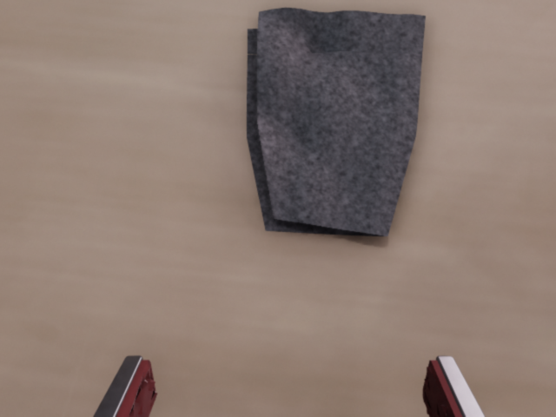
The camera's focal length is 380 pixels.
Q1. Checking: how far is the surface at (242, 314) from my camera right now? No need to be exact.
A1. 19 cm

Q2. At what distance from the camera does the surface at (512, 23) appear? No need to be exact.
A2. 21 cm

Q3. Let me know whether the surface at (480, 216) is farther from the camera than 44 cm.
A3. Nope

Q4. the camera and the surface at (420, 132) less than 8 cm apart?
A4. Nope

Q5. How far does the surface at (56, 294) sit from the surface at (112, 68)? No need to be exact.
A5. 13 cm

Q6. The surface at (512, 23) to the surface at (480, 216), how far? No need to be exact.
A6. 11 cm

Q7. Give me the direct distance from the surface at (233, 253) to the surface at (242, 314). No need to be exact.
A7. 3 cm

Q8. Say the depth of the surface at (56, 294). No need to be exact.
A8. 20 cm

